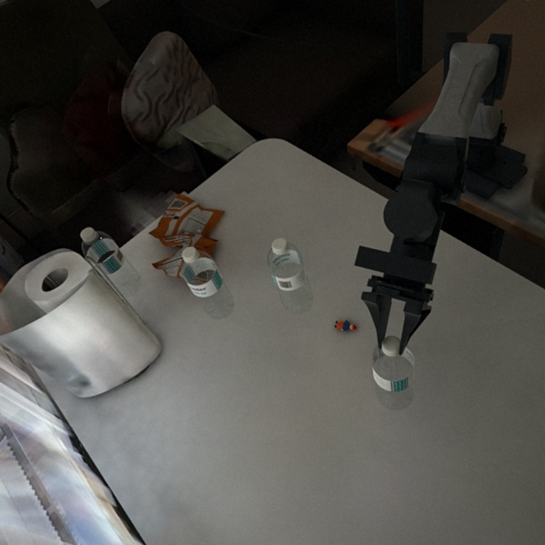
Judging from the image, how far is the paper towel roll located at (x=53, y=326) from the water bottle located at (x=390, y=376)?
Answer: 52.4 cm.
Judge whether the water bottle located at (x=390, y=376) lies more than 60 cm away from the camera. Reply YES or NO.
Answer: YES.
Say how far point (x=127, y=340) is from the pillow located at (x=155, y=86).
Answer: 98.5 cm.
How distant is point (x=28, y=160) from point (x=112, y=149)?
Answer: 28.3 cm.
How far off is point (x=425, y=313) from point (x=482, y=235)?
Answer: 60.5 cm.
What distance is there between point (x=54, y=355) and point (x=209, y=96)?
Answer: 118.6 cm.
Depth reading at point (x=482, y=235)?
Answer: 124.2 cm.
ok so the paper towel roll located at (x=53, y=326) and point (x=112, y=149), which one is further away from the camera in this shot
Answer: Point (x=112, y=149).
